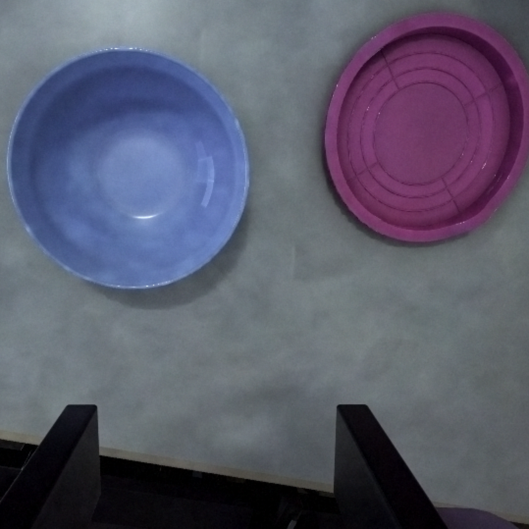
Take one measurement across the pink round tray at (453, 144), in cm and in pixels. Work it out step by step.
Actual span ~ 17.7 cm
Edges: (429, 13), (429, 241)
Span in pixels = 241 - 13 = 228 px
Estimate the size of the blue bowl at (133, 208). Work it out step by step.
Actual span ~ 15.2 cm
Edges: (128, 47), (128, 289)
Span in pixels = 289 - 47 = 242 px
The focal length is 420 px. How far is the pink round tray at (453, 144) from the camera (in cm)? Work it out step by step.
Distance = focal length * actual span / span in pixels = 420 * 17.7 / 228 = 32.6 cm
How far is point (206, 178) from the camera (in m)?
0.325
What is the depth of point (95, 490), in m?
0.090
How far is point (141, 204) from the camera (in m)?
0.334
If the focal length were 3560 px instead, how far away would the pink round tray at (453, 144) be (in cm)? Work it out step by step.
Distance = focal length * actual span / span in pixels = 3560 * 17.7 / 228 = 276.4 cm
